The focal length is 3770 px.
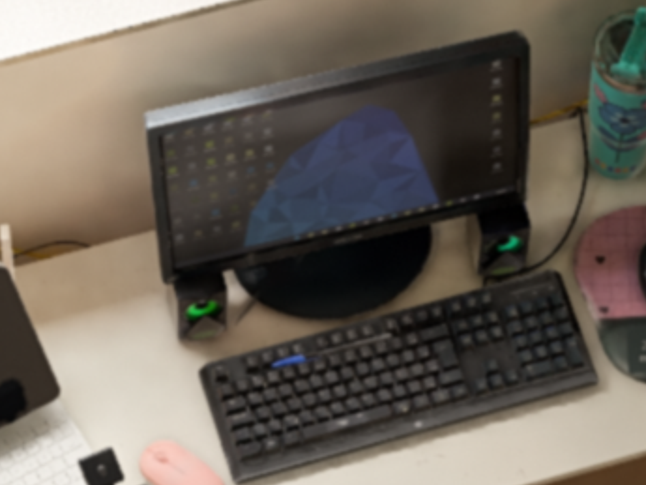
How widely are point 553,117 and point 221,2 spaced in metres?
0.60

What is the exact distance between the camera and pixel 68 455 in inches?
174.06

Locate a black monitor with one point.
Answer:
(343,160)

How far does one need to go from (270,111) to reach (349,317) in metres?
0.36

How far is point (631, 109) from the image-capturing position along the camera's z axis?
4448mm

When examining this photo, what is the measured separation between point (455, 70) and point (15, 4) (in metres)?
0.51

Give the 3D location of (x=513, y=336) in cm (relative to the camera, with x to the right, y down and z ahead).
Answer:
(22.7, 11.2, 448.4)

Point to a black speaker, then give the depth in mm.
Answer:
(199, 313), 4470 mm

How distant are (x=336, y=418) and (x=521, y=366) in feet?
0.76

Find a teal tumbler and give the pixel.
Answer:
[616,120]

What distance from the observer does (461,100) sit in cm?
434.0

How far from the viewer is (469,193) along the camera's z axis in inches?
175.59

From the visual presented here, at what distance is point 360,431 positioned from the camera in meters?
4.43

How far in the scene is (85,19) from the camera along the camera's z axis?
13.956 ft

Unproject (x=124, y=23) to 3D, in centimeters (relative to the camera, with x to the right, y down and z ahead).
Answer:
(-22.4, -24.7, 425.3)

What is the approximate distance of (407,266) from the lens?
4547 mm

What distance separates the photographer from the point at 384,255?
4.55 m

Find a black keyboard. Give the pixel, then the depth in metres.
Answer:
(306,412), 4.425 metres
